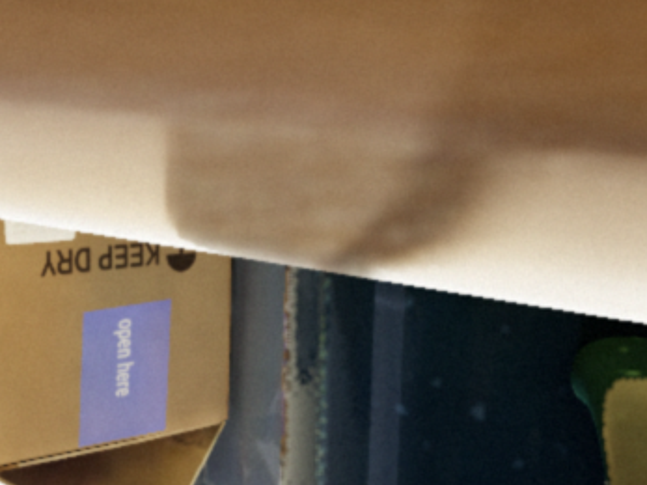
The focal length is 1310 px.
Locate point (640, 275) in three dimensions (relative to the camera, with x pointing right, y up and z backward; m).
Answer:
(0.023, -0.002, -0.094)

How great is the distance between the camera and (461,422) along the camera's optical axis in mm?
174

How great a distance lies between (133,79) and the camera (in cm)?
12.1

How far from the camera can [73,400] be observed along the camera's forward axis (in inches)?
35.73

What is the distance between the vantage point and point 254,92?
112 millimetres

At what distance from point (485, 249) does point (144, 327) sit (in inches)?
33.53

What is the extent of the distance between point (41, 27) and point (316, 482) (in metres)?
0.090

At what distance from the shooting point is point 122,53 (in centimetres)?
12.3

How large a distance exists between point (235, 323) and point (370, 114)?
906 mm

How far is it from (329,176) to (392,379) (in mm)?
76

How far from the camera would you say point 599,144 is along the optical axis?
9.3 cm

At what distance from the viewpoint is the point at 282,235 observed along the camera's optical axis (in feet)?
0.375

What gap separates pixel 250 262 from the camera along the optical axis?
3.253ft

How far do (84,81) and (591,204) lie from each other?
53 mm

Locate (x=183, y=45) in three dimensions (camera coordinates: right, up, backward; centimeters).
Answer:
(-1.2, 1.8, -11.9)

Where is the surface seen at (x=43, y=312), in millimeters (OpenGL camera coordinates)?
(-185, -47, -881)

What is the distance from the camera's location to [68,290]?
89.2 centimetres
